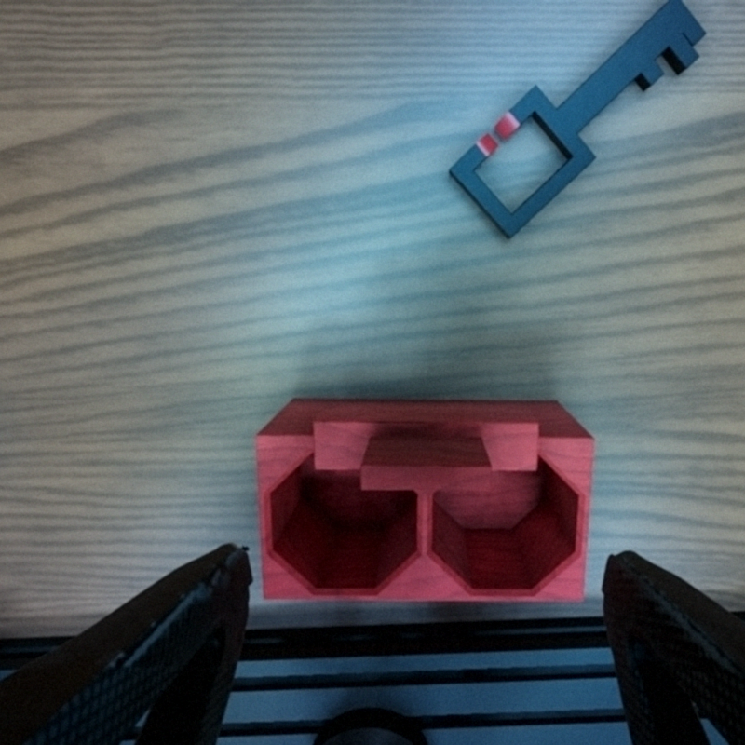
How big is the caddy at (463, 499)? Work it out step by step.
Real span ≈ 10.2 cm
Edges: (258, 498), (590, 501)
Apparent span = √((590 - 258)² + (501 - 498)²) = 332 px
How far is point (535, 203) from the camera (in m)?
0.194
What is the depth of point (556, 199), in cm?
20.1
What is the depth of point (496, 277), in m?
0.206
